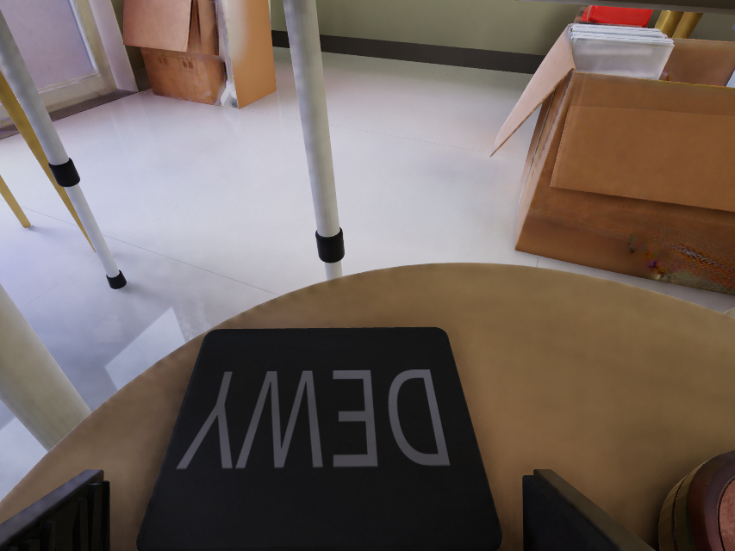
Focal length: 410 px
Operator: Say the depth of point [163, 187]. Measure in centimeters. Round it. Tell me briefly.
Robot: 103 cm, roughly.
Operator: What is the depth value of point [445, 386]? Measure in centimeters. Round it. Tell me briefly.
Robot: It's roughly 11 cm from the lens.
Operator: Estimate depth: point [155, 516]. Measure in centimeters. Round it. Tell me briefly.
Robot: Somewhere near 8 cm.
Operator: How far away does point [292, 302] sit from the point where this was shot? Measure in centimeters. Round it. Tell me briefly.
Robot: Looks like 16 cm.
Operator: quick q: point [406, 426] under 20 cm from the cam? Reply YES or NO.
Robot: YES
